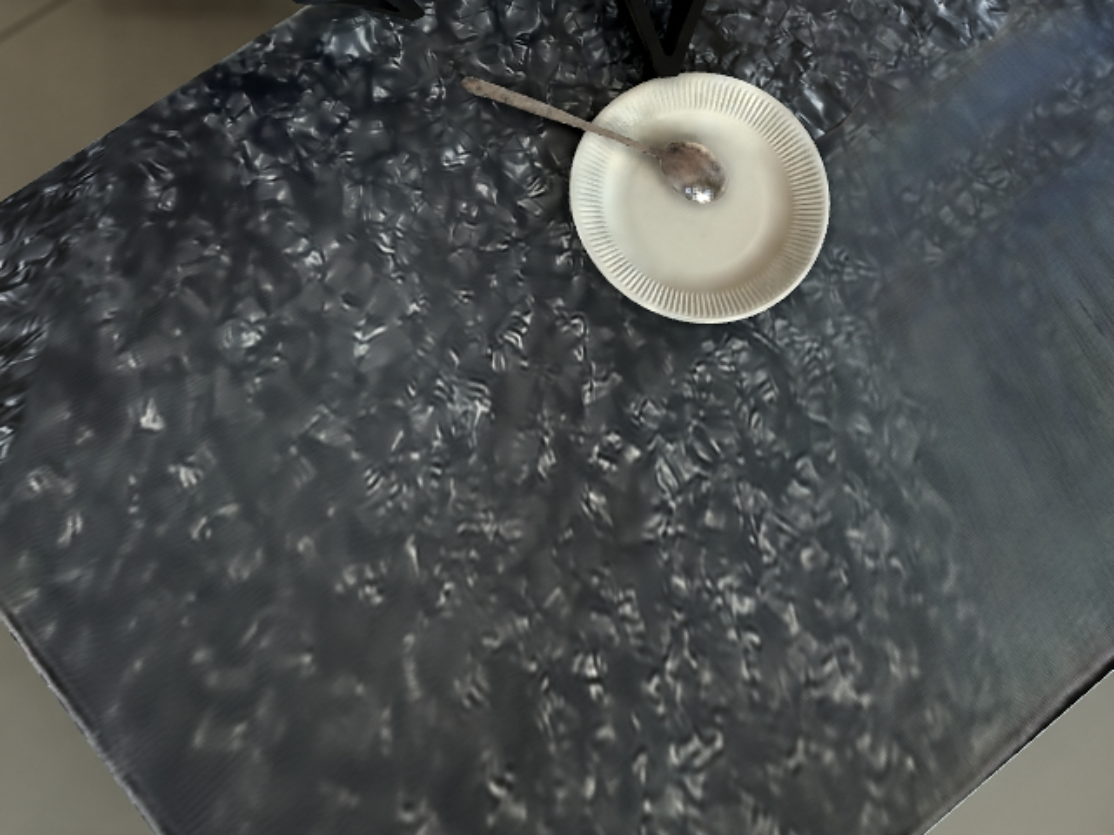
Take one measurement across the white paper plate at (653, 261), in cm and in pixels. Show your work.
Real size ≈ 18.3 cm
Opposite edges: (612, 285), (788, 109)
Size in pixels = √((788 − 612)² + (285 − 109)²) = 249 px
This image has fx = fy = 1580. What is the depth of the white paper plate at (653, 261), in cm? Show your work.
Distance = focal length × real size ÷ size in pixels = 1580 × 18.3 ÷ 249 = 116.1 cm
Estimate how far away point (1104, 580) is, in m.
1.093
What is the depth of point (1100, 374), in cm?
112.5
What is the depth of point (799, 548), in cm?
107.2
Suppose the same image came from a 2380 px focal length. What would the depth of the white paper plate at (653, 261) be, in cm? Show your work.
Distance = focal length × real size ÷ size in pixels = 2380 × 18.3 ÷ 249 = 174.9 cm
